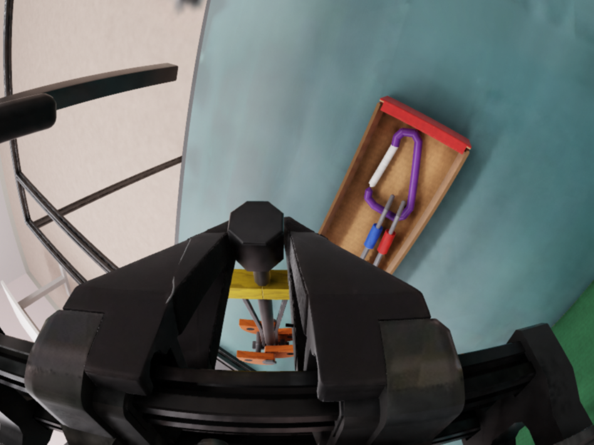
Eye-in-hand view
Q: Which way, and how far, should the hand shift sideways to be centered on the red climbing nut at (385, 240)?
A: My estimate is 10.6 cm to the right.
Q: left or right of the jaws: the blue climbing nut at (372, 240)
A: For the blue climbing nut at (372, 240), it's right.
Q: How far is the carabiner at (395, 141) from where the fingertips are?
A: Around 17.4 cm to the carabiner at (395, 141).
Q: According to the camera on the gripper, do we move up or down to point at the red climbing nut at (385, 240)?
A: Looks like down.
